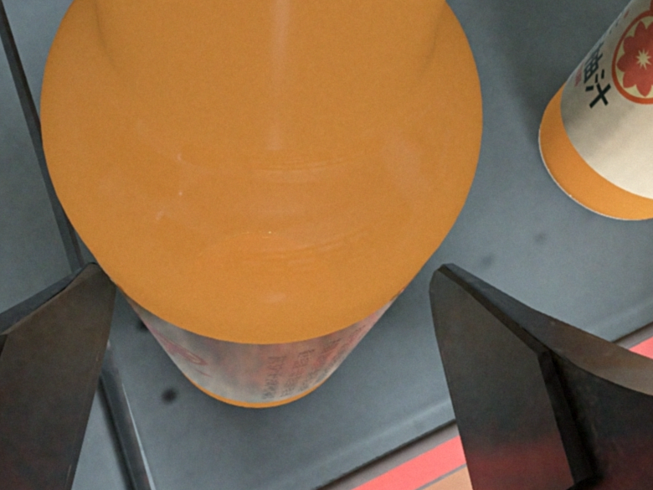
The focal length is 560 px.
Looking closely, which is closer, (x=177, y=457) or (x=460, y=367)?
(x=460, y=367)

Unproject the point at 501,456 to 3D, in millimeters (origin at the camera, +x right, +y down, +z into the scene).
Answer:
(33, 41, 111)

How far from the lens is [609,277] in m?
0.22

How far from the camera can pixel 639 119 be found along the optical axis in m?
0.18

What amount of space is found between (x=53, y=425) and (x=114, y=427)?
7.1 cm

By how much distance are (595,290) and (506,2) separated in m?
0.14

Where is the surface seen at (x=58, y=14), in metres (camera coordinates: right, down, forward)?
(-0.117, -0.100, 0.232)

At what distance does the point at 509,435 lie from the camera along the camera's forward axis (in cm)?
10.6

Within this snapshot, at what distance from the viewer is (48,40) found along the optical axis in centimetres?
22.6

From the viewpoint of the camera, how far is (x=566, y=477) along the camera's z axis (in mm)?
86

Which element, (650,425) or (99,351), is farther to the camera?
(99,351)

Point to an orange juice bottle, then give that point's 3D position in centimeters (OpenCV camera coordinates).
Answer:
[235,154], at (-0.9, -0.9, 5.7)

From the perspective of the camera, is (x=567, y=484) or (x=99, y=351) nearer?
(x=567, y=484)

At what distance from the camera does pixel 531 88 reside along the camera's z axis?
0.25m

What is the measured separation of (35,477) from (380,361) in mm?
117

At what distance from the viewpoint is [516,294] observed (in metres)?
0.21

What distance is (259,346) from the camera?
0.08m

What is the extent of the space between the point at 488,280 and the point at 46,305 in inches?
6.11
